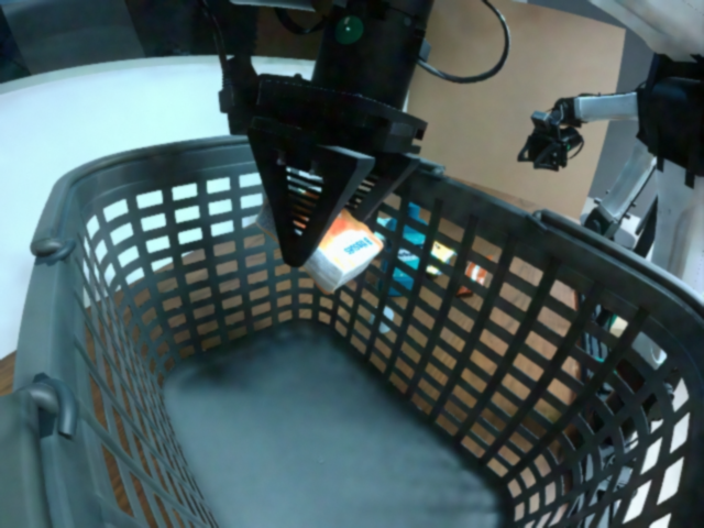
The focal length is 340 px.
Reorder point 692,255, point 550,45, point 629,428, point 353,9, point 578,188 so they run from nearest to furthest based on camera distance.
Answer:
point 353,9 → point 692,255 → point 629,428 → point 550,45 → point 578,188

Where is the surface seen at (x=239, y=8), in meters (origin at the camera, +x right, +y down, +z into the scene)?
(-0.231, -0.525, 0.536)

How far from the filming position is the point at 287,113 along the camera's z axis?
6.00 inches

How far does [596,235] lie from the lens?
18.3cm

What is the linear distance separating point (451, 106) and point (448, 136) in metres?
0.129

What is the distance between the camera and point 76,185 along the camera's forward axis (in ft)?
0.643

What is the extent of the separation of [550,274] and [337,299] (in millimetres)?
260

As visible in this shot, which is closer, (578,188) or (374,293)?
(374,293)

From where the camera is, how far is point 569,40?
850mm

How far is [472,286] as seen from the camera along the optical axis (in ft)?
0.872

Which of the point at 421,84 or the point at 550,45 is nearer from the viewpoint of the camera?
the point at 550,45

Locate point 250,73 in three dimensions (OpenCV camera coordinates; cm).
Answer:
(-6.8, -12.8, 19.8)

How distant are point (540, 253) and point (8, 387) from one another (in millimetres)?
648

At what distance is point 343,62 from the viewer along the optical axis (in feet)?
0.506

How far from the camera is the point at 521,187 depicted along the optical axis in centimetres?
120.6

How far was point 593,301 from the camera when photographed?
18.6cm

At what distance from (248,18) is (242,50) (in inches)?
2.93
